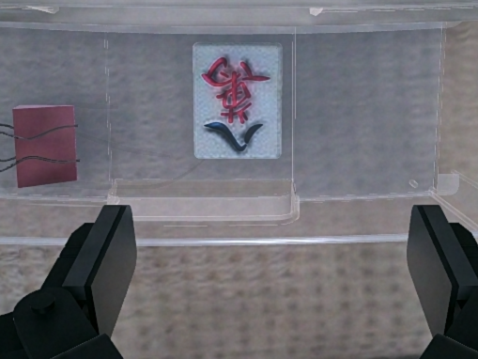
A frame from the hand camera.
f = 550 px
[request] How wide must the gripper open to fit around the white mahjong tile @ x=245, y=101? Give it in centimeters.
[reply] 3.2 centimetres
